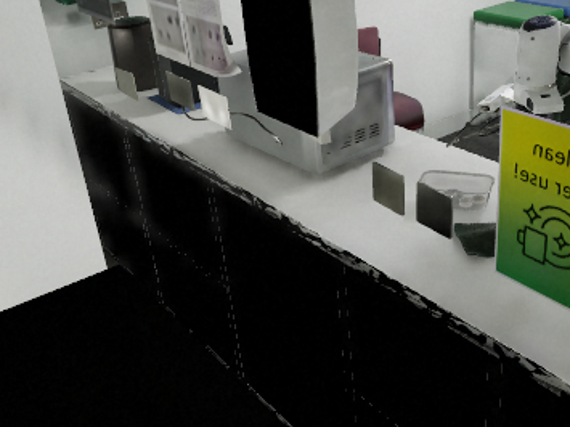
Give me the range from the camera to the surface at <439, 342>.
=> 1.41 m.
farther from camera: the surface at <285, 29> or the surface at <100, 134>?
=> The surface at <100, 134>.
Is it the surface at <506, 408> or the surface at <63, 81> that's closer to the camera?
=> The surface at <506, 408>.
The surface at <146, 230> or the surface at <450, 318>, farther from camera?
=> The surface at <146, 230>.
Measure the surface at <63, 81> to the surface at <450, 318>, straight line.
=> 2.13 m.
